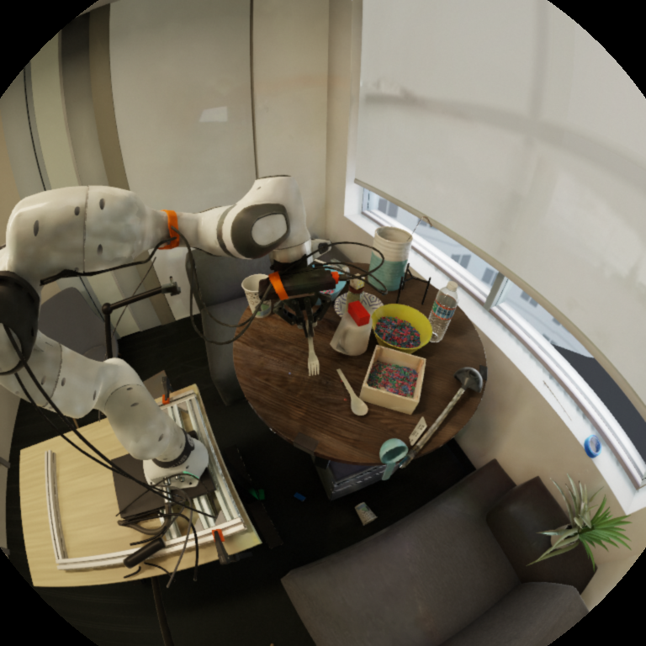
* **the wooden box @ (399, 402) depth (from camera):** 0.574 m
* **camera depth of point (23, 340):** 0.156 m
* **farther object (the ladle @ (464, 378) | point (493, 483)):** point (493, 483)
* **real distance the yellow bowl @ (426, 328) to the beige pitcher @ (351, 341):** 0.228 m
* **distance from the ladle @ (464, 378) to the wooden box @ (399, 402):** 0.179 m
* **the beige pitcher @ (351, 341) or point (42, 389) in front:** point (42, 389)
